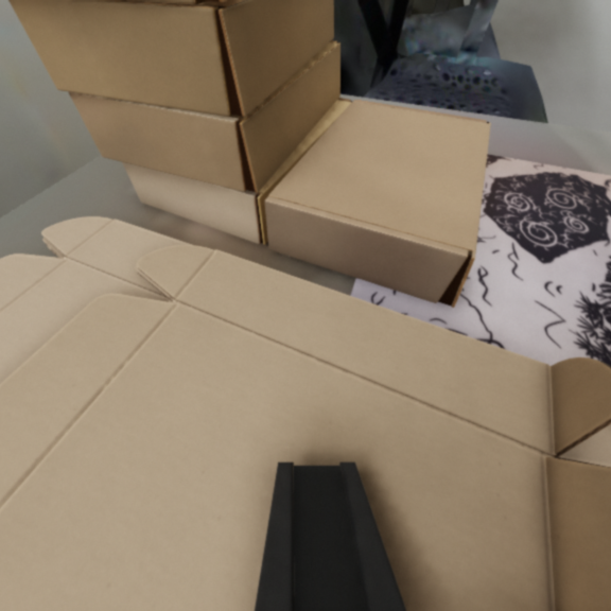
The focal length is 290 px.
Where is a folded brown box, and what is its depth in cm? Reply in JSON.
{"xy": [344, 203], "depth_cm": 17.5}
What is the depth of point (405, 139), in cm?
22.6
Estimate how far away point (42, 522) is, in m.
0.094
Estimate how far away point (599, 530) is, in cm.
7.8
